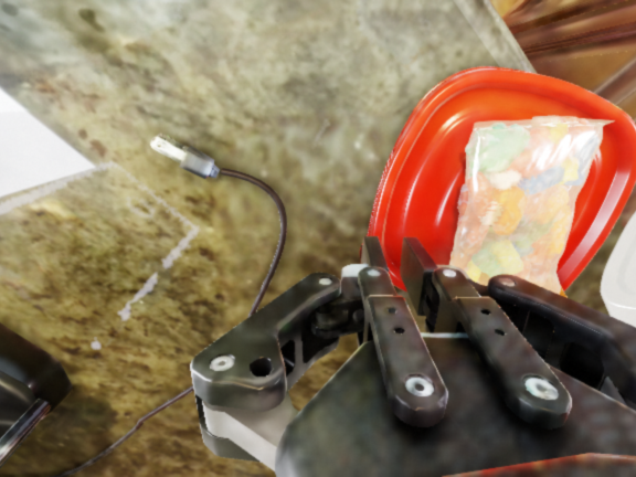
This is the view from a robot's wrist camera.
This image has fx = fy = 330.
(1) Report the point-to-point distance between the spot at [349, 378] and the black power cable at [199, 166]. Report lengths in cm. Just the number.
Solution: 16.9
(2) Tell me which of the black power cable at [199, 166] and the spot at [349, 378] is more distant from the lens.
Solution: black power cable at [199, 166]
(3) Could you check which is nearer to the camera, the spot at [413, 101] or the spot at [515, 12]?
Solution: spot at [413, 101]
(4) Report the depth difference of the spot at [95, 28] with respect to the spot at [319, 279]. Report lengths in cm. Just the number.
Solution: 7.0
(5) From where this photo was taken, how far away is the spot at [126, 410], in cm? Just the number.
Solution: 30.8
(6) Are the camera and the spot at [621, 158] separated by more than 9 cm?
Solution: yes
(7) Please determine how far apart the spot at [413, 101] and the spot at [621, 158] are. Report lengths in cm. Just the number.
Solution: 13.7
